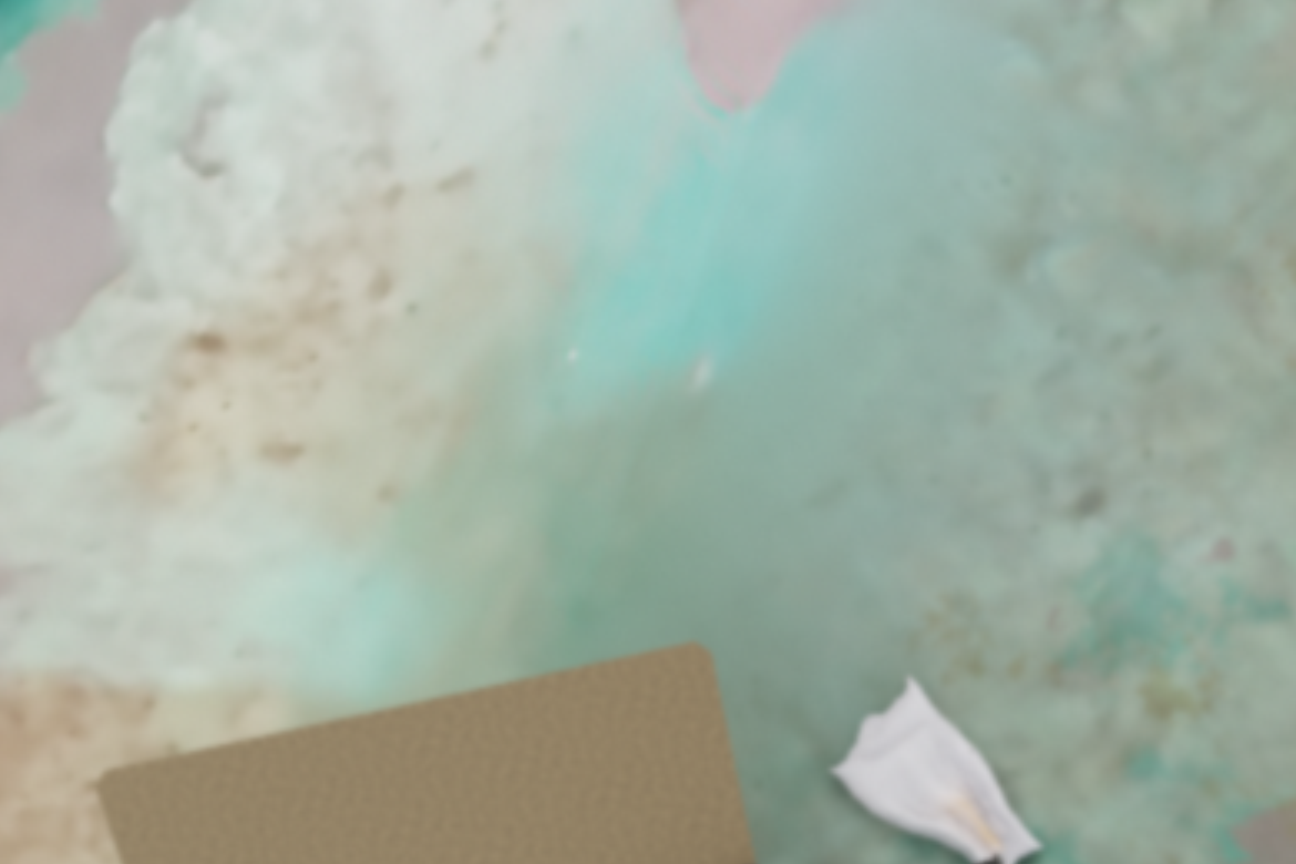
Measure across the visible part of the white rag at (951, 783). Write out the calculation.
Actual size ~ 10.2 cm
Edge pixels: (905, 830), (980, 756)
Size in pixels = sqrt((980 - 905)**2 + (830 - 756)**2) = 105 px
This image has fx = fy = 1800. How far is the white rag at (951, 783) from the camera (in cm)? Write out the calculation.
Distance = focal length * actual size / size in pixels = 1800 * 10.2 / 105 = 174.9 cm
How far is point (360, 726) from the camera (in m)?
1.236
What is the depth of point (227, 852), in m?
1.218
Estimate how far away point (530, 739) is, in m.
1.224
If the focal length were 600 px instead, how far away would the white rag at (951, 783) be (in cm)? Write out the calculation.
Distance = focal length * actual size / size in pixels = 600 * 10.2 / 105 = 58.3 cm
